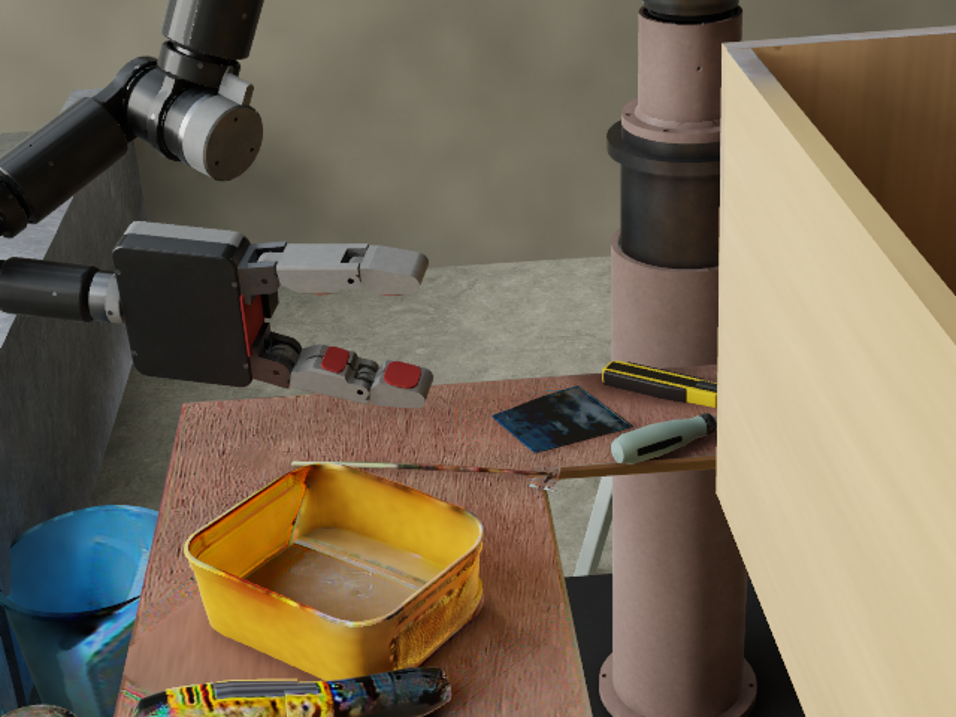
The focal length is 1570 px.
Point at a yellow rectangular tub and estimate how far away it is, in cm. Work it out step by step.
Location: (293, 583)
Edges: (210, 521), (467, 622)
Apparent span = sqrt((467 - 210)**2 + (622 - 521)**2) = 276 px
Actual span ~ 21.2 cm
Depth = focal length * actual span / apparent span = 1570 * 21.2 / 276 = 120.6 cm
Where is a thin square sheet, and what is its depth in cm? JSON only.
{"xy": [584, 410], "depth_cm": 147.4}
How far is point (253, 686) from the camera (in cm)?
106.4
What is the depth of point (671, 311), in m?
1.60
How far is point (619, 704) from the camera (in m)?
1.89
